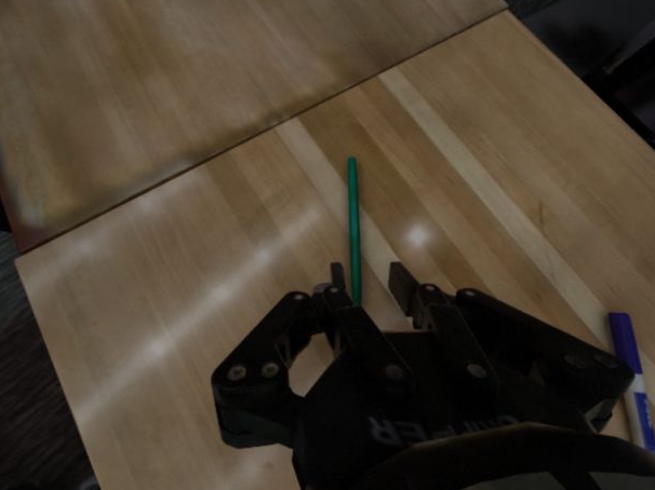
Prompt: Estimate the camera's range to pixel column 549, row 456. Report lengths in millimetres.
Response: 31

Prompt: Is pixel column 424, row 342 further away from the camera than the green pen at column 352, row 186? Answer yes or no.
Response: no

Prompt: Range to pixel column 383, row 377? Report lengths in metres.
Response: 0.065

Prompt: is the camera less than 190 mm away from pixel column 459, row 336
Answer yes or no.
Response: yes

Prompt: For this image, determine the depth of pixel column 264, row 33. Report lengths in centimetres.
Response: 26.4

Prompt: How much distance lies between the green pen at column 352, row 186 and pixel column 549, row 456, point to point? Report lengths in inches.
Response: 7.9

